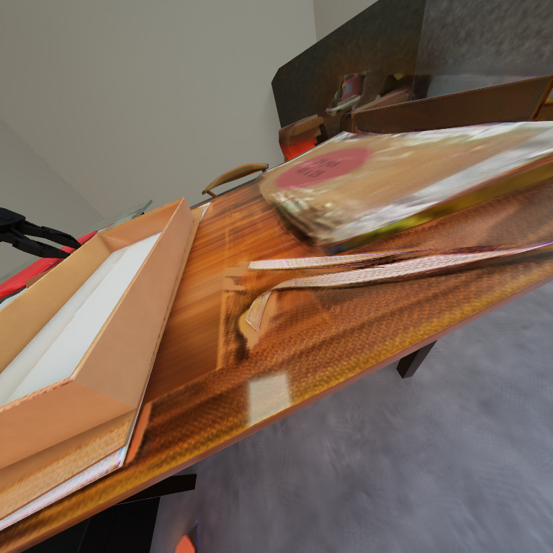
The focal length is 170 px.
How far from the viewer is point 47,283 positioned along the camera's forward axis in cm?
32.4

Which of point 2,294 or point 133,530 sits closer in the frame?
point 133,530

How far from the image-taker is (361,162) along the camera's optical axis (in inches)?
15.11

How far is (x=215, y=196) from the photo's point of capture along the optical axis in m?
1.12

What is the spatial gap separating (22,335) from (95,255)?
237 mm

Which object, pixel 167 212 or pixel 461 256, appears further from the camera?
pixel 167 212

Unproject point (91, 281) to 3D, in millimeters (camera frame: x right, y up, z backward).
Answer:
(-420, -12, -388)

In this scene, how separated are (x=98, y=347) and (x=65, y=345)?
0.20 metres

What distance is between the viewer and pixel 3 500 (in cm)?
12.8

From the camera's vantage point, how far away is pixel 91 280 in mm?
393

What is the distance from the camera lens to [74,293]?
1.207ft

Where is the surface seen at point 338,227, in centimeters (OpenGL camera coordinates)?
(8.7, 7.0, -24.2)

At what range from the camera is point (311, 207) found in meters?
0.31

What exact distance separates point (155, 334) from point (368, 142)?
643mm

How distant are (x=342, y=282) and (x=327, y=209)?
157 mm

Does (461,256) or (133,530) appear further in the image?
(133,530)

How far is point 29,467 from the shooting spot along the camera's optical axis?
0.457 feet
